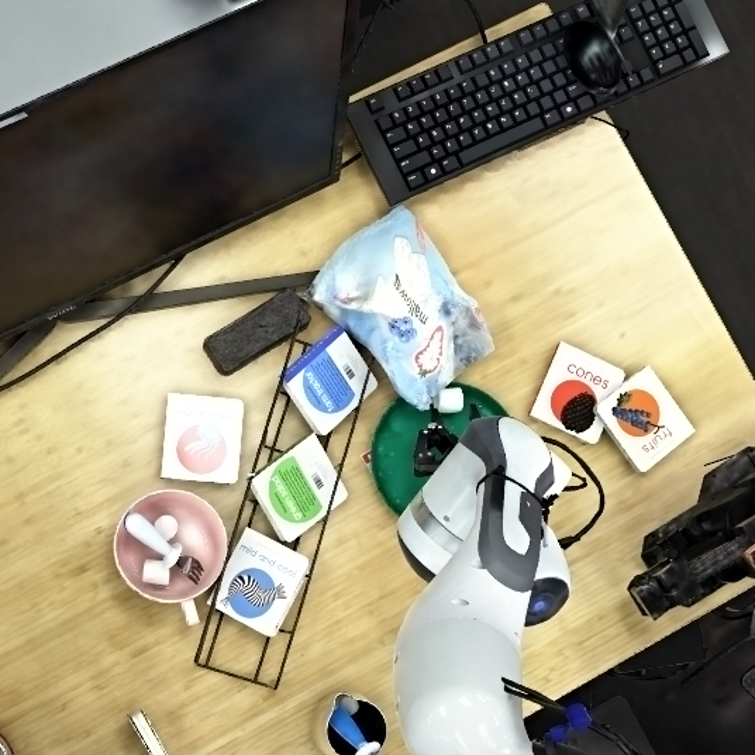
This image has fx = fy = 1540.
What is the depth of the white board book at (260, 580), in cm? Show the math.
Physical size: about 9.9 cm
Edge pixels: (240, 621), (280, 543)
Size in the image = sqrt((280 - 240)^2 + (621 - 543)^2) = 88 px
Distance = focal length * physical size / size in the image = 1540 * 9.9 / 88 = 173.2 cm
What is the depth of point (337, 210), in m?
1.867
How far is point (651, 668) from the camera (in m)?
2.596
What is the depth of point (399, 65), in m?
2.694
